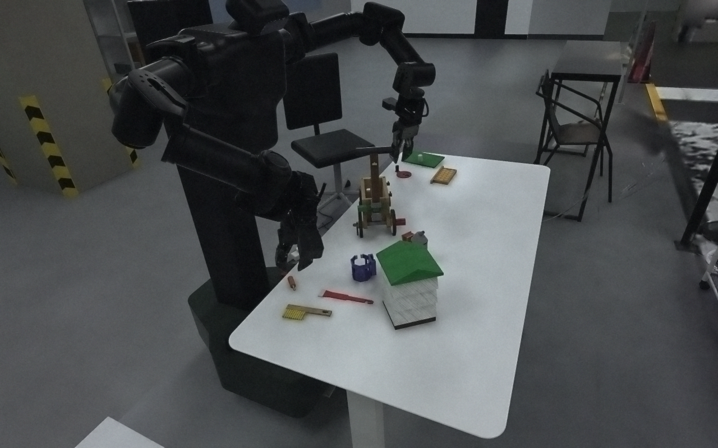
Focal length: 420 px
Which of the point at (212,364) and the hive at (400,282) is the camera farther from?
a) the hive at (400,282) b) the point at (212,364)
b)

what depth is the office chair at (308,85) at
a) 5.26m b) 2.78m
b)

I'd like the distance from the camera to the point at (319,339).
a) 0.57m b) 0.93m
b)

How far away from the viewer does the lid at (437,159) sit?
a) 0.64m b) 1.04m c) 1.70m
c)

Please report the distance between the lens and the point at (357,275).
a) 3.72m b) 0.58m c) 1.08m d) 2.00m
c)

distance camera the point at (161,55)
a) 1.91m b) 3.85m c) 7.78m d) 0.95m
d)

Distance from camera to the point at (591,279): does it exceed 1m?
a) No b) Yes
b)

